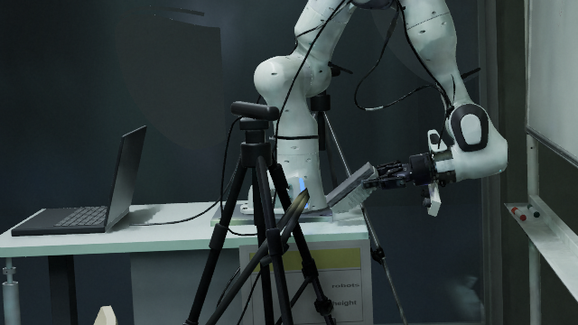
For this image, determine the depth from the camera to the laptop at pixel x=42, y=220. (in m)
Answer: 2.76
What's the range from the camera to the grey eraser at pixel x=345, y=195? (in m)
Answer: 2.57
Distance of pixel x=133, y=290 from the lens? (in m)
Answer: 2.59
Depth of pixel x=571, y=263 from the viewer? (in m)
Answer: 2.36
